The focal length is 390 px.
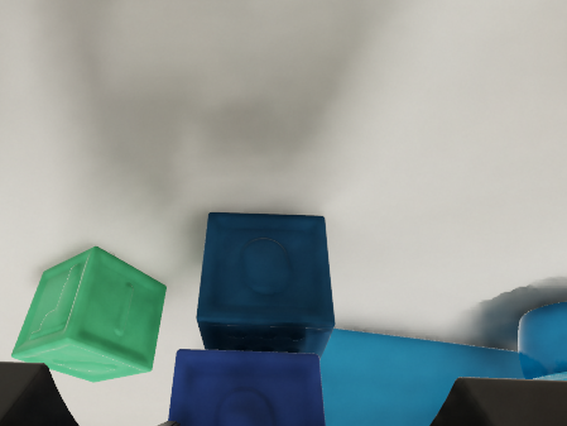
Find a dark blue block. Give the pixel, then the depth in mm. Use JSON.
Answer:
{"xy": [264, 307], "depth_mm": 154}

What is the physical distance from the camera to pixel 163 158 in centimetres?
15.4

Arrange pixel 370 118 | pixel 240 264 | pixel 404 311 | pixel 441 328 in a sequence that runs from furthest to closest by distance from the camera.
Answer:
pixel 441 328 → pixel 404 311 → pixel 240 264 → pixel 370 118

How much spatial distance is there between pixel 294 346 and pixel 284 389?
37mm

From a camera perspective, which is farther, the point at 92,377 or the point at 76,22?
the point at 92,377

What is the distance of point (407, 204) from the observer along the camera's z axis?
17.8 centimetres

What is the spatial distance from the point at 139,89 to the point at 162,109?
10 millimetres

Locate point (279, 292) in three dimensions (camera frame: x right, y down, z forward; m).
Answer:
(-0.002, 0.032, 0.159)

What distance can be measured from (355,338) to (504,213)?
13.8 centimetres

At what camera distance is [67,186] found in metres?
0.166

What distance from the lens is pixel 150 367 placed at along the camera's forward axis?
0.204 m

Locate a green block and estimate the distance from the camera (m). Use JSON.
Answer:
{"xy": [107, 298], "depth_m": 0.197}

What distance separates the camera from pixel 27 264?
0.714 ft

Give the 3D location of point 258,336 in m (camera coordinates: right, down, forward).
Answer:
(-0.011, 0.053, 0.165)

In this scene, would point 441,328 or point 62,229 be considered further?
point 441,328

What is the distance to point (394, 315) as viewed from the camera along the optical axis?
0.878 feet

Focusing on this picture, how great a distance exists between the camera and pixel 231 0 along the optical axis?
0.110 m

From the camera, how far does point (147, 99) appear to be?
13.3 centimetres

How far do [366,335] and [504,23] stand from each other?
0.216 metres
